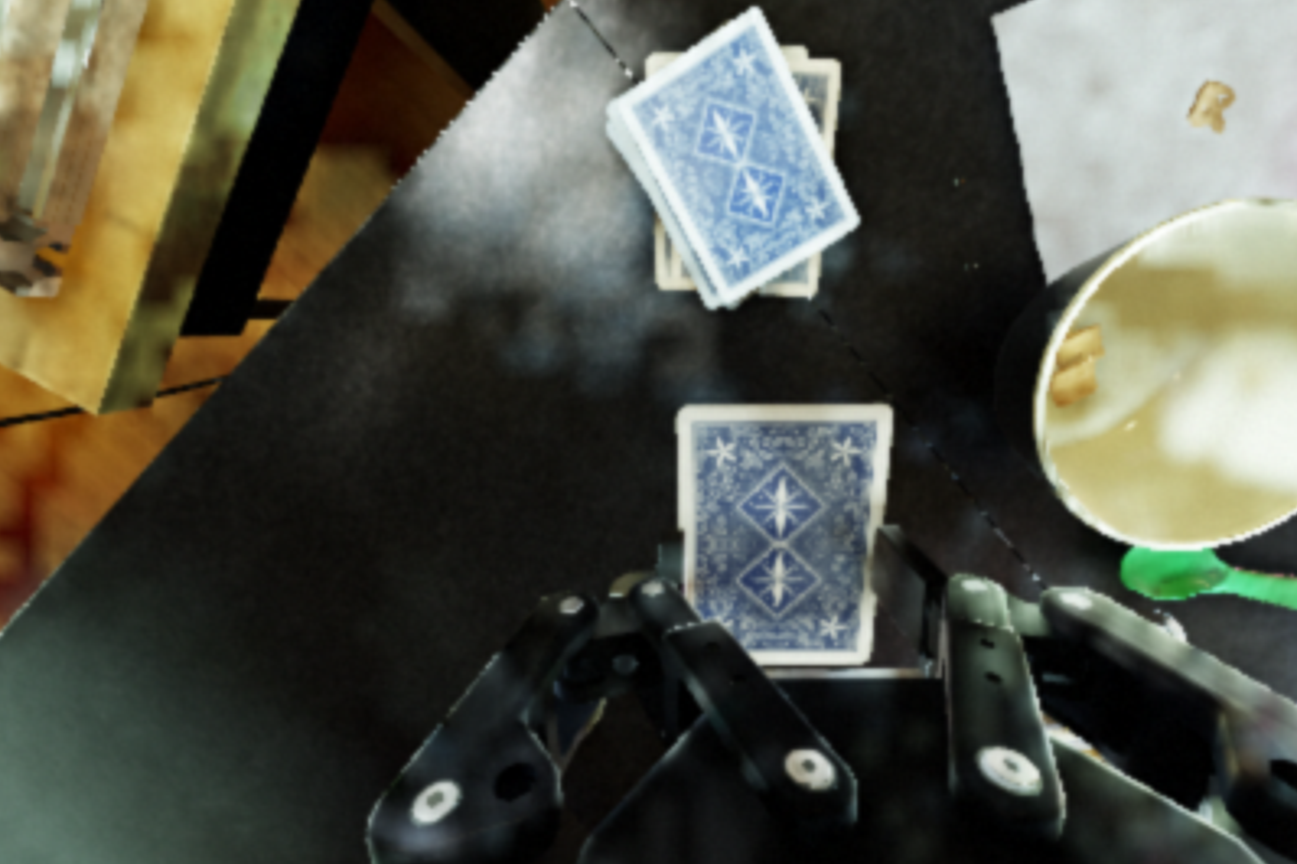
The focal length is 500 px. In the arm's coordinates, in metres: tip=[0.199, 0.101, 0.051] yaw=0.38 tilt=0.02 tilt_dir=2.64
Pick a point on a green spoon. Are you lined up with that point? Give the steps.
Green spoon: at (1171, 572)
Spot straight below the gripper: (750, 477)
Offset right in the image ≈ 0.205 m
Offset up in the image ≈ -0.048 m
Image right, in the arm's axes = (cos(yaw), sin(yaw)) = (cos(0.38), sin(0.38)) = (0.929, 0.371)
Image up, in the arm's axes = (-sin(yaw), cos(yaw)) = (-0.371, 0.929)
Move = offset right × image right + offset up × image up = 0.205 × (0.929, 0.371) + (-0.048) × (-0.371, 0.929) = (0.208, 0.031) m
Goal = tip + move = (0.199, 0.101) + (0.208, 0.031) = (0.407, 0.132) m
Distance to move = √(0.208² + 0.031²) = 0.210 m
Lined up (within 0.02 m)? 0.210 ≥ 0.02, so no
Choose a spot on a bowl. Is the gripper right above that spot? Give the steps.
Bowl: at (1194, 353)
Spot straight below the gripper: (750, 477)
Offset right in the image ≈ 0.180 m
Offset up in the image ≈ 0.057 m
Image right, in the arm's axes = (cos(yaw), sin(yaw)) = (cos(0.38), sin(0.38)) = (0.929, 0.371)
Image up, in the arm's axes = (-sin(yaw), cos(yaw)) = (-0.371, 0.929)
Move = offset right × image right + offset up × image up = 0.180 × (0.929, 0.371) + 0.057 × (-0.371, 0.929) = (0.146, 0.120) m
Goal = tip + move = (0.199, 0.101) + (0.146, 0.120) = (0.345, 0.221) m
Distance to move = √(0.146² + 0.120²) = 0.189 m
Lined up (within 0.02 m)? 0.189 ≥ 0.02, so no
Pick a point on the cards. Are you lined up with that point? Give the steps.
Cards: at (819, 105)
Spot straight below the gripper: (750, 477)
Offset right in the image ≈ 0.024 m
Offset up in the image ≈ 0.156 m
Image right, in the arm's axes = (cos(yaw), sin(yaw)) = (cos(0.38), sin(0.38)) = (0.929, 0.371)
Image up, in the arm's axes = (-sin(yaw), cos(yaw)) = (-0.371, 0.929)
Move = offset right × image right + offset up × image up = 0.024 × (0.929, 0.371) + 0.156 × (-0.371, 0.929) = (-0.036, 0.154) m
Goal = tip + move = (0.199, 0.101) + (-0.036, 0.154) = (0.163, 0.255) m
Distance to move = √((-0.036)² + 0.154²) = 0.158 m
Lined up (within 0.02 m)? 0.158 ≥ 0.02, so no
